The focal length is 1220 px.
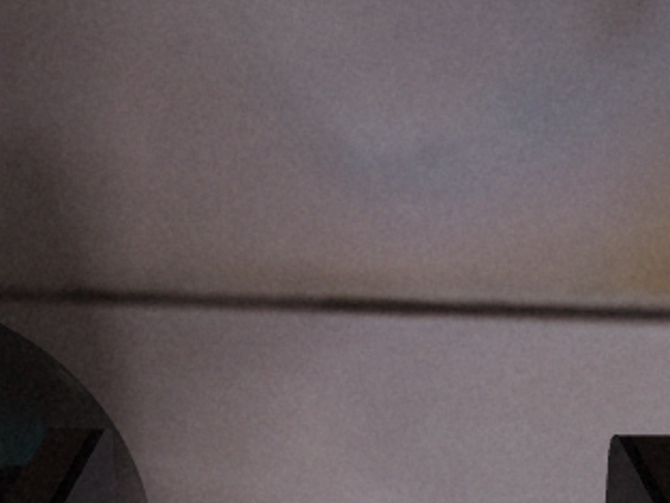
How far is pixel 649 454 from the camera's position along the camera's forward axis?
14.3cm

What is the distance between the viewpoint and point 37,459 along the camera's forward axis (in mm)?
141

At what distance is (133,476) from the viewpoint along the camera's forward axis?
587mm

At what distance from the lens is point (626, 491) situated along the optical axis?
0.14 m

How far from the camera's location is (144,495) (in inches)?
23.50

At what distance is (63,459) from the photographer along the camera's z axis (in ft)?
0.46

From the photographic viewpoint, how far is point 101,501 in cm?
14.9
